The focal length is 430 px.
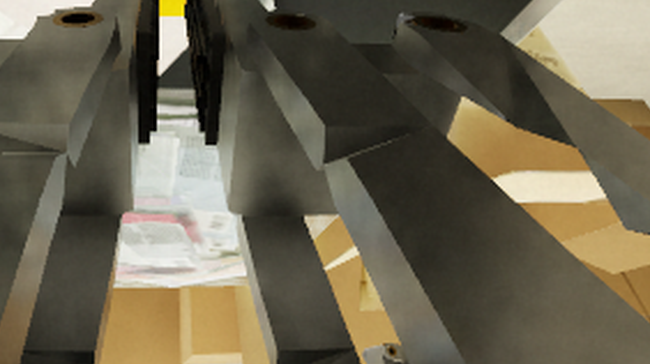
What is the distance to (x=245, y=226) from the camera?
62 mm

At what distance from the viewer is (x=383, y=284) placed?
0.027m

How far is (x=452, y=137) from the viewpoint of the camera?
2.484ft

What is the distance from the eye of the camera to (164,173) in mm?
312

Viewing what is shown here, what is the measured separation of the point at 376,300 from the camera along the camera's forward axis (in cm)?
93.0

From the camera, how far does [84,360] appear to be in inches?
1.68

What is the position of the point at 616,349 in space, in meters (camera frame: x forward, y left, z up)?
(0.024, -0.010, -0.006)

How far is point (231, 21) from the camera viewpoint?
0.062 metres

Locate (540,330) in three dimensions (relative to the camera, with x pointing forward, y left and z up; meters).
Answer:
(0.024, -0.008, -0.006)

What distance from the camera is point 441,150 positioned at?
0.034 meters

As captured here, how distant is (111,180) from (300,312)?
2.7 cm

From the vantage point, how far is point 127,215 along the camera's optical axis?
351 millimetres

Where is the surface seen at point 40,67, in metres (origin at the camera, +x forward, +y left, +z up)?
(0.032, 0.025, 0.010)
